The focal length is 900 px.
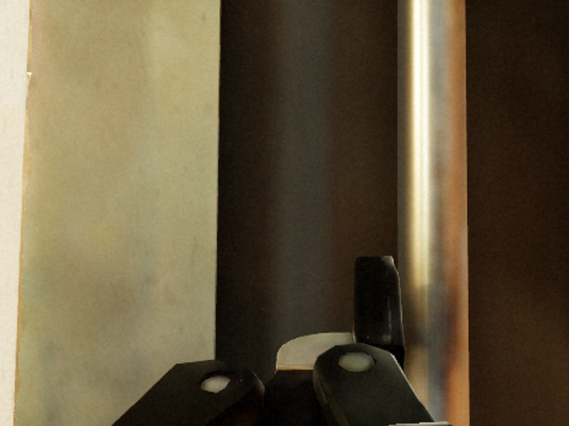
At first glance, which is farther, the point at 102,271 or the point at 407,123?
the point at 407,123

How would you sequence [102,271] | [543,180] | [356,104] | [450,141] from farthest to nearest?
[543,180], [356,104], [450,141], [102,271]

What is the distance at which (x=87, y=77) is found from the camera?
0.16 meters

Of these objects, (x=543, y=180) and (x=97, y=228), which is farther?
(x=543, y=180)

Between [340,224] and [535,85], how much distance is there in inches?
2.84

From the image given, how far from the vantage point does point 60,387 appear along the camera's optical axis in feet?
0.49

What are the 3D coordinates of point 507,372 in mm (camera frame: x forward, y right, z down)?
(220, 55, 40)

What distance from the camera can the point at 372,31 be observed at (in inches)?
8.24

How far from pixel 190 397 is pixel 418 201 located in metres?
0.08

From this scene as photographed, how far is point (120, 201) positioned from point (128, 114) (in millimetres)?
16

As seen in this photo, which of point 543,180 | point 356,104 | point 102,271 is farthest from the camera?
point 543,180

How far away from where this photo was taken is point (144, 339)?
0.16 metres

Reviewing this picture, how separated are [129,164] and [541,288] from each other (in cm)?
11.9

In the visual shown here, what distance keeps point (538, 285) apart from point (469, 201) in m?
0.03

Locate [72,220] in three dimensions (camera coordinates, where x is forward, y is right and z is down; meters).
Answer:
(0.153, -0.036, 0.001)

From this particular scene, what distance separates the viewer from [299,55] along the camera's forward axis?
0.20 m

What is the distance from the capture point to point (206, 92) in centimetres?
16.7

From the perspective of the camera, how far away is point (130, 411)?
0.11 metres

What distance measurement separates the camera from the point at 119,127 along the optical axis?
0.16 metres

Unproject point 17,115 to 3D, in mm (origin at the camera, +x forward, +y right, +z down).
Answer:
(157, -46, -17)

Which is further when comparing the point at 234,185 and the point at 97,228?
the point at 234,185

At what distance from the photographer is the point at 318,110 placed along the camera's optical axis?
0.20 m

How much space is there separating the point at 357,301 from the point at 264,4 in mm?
80
